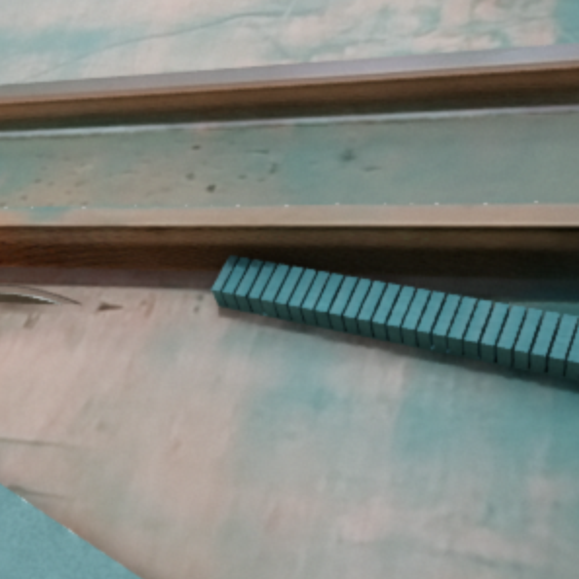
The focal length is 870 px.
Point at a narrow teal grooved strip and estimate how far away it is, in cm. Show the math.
Location: (418, 310)
Edge pixels: (509, 366), (521, 306)
Apparent size = sqrt((521 - 509)**2 + (366 - 306)**2) = 61 px
Real size ~ 3.1 cm
Distance = focal length * real size / apparent size = 870 * 3.1 / 61 = 44.2 cm
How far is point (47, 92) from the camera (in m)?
0.623
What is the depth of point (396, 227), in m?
0.463
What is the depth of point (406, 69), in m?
0.526
